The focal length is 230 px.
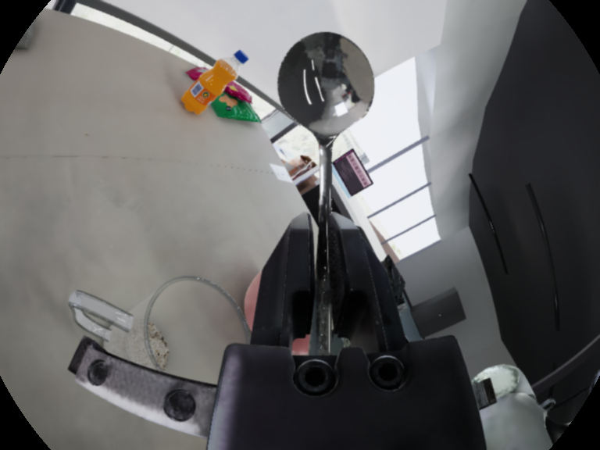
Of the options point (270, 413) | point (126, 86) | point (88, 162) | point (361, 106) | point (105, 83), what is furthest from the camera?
point (126, 86)

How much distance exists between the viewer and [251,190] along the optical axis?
1.533 feet

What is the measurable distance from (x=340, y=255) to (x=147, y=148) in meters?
0.326

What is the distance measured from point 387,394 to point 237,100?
0.687 metres

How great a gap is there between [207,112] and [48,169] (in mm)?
386

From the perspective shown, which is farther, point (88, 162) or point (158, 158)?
point (158, 158)

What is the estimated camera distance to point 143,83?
0.985ft

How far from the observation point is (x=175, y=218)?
0.268 m

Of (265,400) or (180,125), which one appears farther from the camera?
(180,125)

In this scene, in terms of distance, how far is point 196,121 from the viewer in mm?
404

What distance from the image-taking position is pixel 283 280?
0.215ft

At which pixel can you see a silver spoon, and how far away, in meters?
[333,74], 0.091 meters

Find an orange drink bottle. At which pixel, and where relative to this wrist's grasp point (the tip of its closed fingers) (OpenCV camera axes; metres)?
[208, 86], offset (-0.182, -0.257, 0.254)

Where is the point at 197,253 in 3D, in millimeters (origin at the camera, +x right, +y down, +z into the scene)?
(-131, 36, 275)

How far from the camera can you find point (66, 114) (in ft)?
0.506

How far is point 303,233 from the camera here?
0.240 feet

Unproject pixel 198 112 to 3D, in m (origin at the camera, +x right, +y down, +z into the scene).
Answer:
(-0.210, -0.231, 0.406)

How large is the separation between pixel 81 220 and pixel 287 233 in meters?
0.220

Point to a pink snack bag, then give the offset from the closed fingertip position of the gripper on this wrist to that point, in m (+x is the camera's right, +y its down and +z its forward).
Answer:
[231, 89], offset (-0.196, -0.363, 0.430)

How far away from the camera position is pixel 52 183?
5.16 inches
